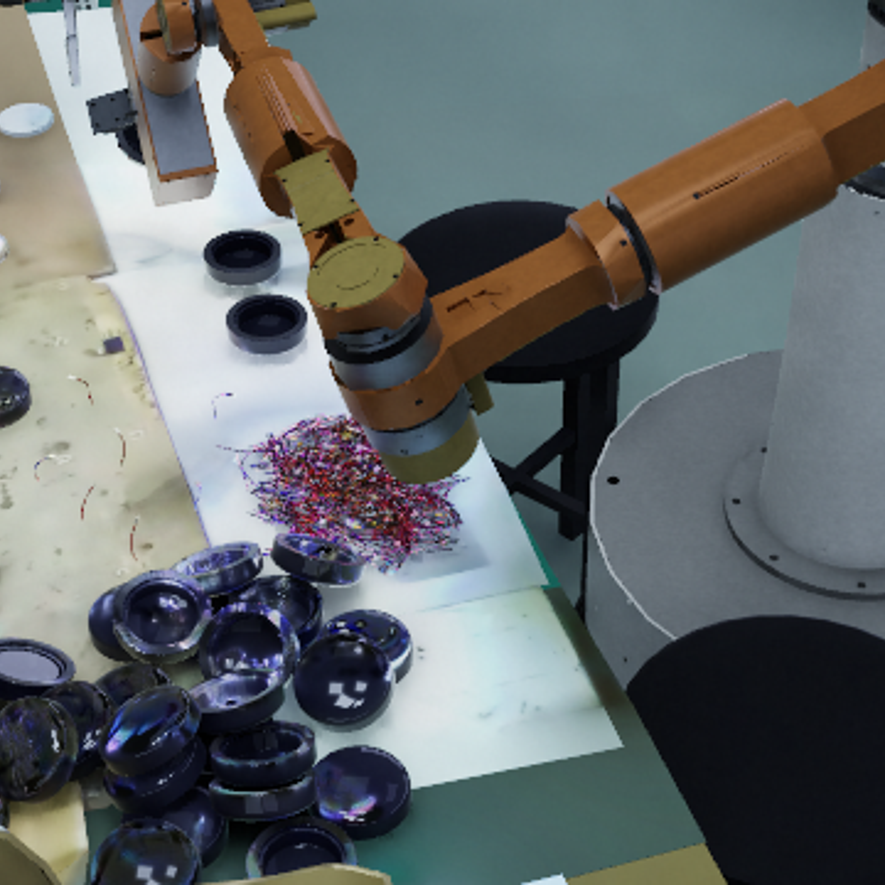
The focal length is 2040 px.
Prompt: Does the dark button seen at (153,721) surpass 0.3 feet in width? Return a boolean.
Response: False

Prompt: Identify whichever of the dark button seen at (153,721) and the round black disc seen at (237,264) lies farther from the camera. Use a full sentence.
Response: Comparing how far the dark button seen at (153,721) and the round black disc seen at (237,264) are from the camera, the farther is the round black disc.

